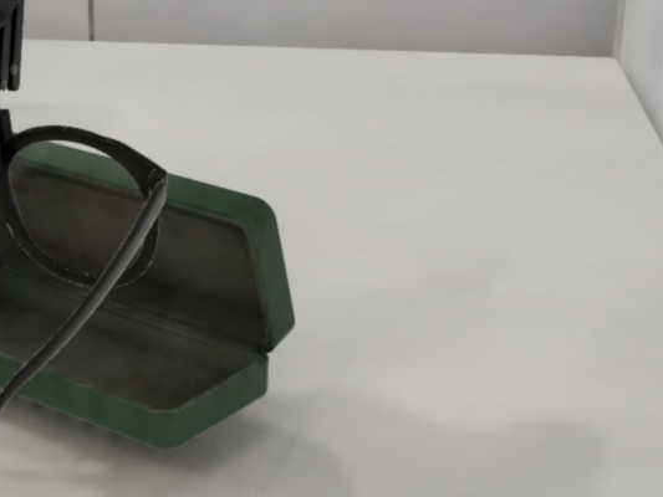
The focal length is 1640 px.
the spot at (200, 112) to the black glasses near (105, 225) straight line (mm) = 529
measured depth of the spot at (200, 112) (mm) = 1078
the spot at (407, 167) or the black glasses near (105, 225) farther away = spot at (407, 167)
